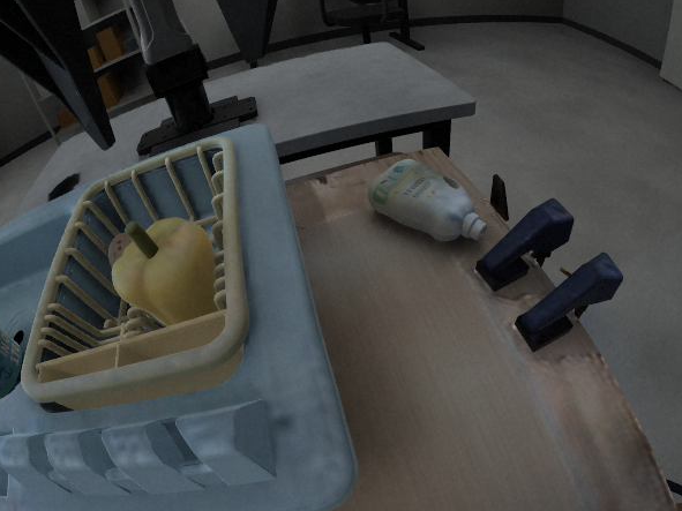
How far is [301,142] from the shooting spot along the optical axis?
1.450ft

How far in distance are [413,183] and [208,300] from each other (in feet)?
0.598

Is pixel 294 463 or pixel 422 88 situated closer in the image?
pixel 294 463

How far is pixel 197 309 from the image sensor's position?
0.503 feet

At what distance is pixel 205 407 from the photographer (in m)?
0.118

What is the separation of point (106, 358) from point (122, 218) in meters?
0.149

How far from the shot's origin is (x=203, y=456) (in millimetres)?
90

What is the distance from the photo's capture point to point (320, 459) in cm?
10.2

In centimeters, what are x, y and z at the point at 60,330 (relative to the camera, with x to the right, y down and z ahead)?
(-15.8, 4.3, 15.7)

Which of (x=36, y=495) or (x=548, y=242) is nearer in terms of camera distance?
(x=36, y=495)

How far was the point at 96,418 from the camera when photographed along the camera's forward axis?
4.53 inches

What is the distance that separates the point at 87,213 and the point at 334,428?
0.766 feet

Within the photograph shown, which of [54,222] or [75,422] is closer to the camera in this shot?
[75,422]

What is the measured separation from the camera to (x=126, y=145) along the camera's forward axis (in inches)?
20.68

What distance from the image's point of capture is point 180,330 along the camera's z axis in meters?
0.138

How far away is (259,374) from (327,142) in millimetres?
378

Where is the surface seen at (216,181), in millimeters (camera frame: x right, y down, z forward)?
(-79, -47, 215)
